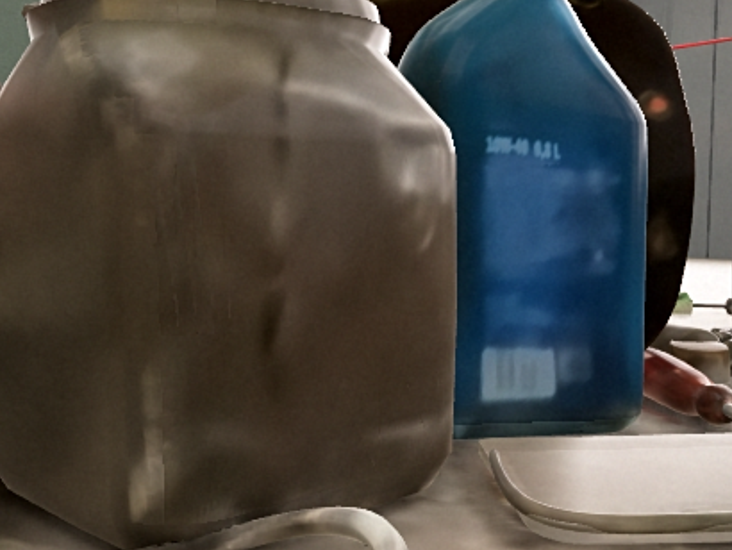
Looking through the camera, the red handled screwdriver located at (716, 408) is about 37 centimetres away.
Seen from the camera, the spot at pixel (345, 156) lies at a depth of 25 centimetres.
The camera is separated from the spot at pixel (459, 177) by 35 centimetres.
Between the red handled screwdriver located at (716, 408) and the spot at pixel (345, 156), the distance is 22 centimetres.
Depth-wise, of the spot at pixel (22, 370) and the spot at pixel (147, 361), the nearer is the spot at pixel (147, 361).
